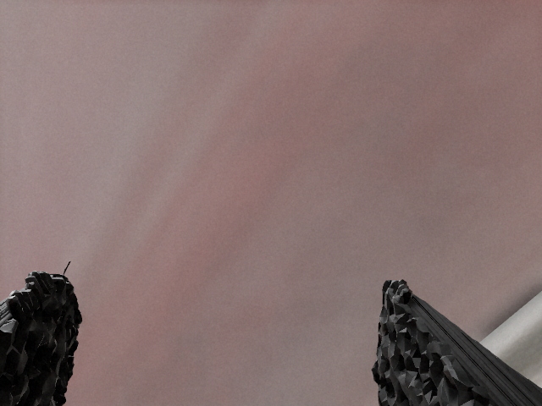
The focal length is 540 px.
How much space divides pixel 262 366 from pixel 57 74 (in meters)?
0.154

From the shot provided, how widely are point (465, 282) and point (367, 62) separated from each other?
0.264 ft

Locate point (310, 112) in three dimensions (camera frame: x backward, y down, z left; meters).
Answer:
(-0.184, -0.031, -0.014)

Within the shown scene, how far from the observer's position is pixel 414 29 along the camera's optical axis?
0.543 ft

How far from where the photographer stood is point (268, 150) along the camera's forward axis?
19.3 cm

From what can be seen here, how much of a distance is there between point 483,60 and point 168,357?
0.170 m

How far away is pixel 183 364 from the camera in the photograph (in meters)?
0.231

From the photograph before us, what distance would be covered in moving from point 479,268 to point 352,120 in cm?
6.5

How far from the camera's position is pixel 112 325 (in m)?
0.239

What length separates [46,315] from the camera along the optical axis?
8.6cm

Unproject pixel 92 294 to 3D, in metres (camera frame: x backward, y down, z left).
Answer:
(-0.241, 0.041, 0.080)

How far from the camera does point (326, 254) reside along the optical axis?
0.196 metres

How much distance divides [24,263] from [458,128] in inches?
8.22

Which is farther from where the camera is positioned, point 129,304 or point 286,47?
point 129,304

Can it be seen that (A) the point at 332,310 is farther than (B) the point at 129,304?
No

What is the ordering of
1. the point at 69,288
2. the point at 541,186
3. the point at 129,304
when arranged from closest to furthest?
the point at 69,288 < the point at 541,186 < the point at 129,304

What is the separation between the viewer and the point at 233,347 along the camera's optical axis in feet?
0.722

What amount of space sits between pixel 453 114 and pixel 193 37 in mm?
97

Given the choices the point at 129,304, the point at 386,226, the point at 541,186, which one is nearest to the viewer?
the point at 541,186

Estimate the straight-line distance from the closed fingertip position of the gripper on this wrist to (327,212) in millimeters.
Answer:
97

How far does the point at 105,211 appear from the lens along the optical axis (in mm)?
231

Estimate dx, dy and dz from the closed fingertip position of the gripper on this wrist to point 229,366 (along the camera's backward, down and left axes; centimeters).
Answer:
(-12.3, 4.9, 1.0)

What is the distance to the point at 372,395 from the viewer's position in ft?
0.668

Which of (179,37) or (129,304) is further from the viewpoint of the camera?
(129,304)

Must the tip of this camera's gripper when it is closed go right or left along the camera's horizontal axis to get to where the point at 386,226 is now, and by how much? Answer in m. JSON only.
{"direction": "right", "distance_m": 0.048}

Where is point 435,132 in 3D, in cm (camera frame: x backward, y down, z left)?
(-17.2, -2.3, -5.3)

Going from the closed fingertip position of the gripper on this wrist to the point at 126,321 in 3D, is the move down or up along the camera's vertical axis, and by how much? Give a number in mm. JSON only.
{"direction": "down", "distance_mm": 33}
